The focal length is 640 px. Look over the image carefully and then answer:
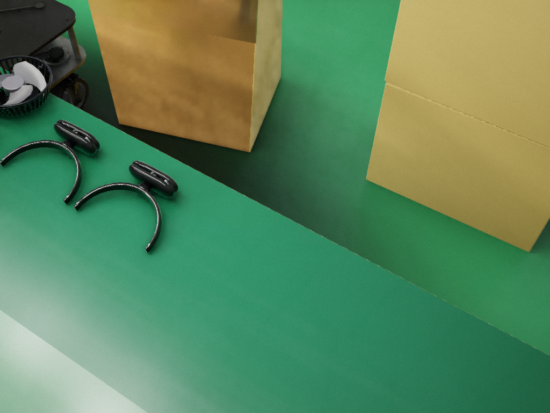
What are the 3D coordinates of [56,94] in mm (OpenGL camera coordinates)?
(-732, 375, -2144)

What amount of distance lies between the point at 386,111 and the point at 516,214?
1.607ft

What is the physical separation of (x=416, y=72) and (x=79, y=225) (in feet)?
3.418

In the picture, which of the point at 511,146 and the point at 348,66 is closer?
the point at 511,146

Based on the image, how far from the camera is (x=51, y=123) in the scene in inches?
48.19

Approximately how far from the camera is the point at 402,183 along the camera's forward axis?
2053 millimetres

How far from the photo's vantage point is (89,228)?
3.524ft

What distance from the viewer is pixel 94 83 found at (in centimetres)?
240.0

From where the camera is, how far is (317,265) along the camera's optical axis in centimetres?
103.9

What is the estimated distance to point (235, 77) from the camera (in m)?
1.962

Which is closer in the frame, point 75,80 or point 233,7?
point 233,7

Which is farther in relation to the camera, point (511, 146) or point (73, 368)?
point (511, 146)

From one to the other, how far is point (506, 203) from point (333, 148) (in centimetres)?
61.8

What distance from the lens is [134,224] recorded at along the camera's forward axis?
42.56 inches

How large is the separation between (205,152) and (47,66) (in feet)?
3.198

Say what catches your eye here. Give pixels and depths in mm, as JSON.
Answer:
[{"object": "black stand bracket", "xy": [157, 177], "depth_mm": 1085}]

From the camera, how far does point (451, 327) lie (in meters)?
0.975

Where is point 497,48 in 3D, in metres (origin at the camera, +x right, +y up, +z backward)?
(0.538, 0.383, -1.549)
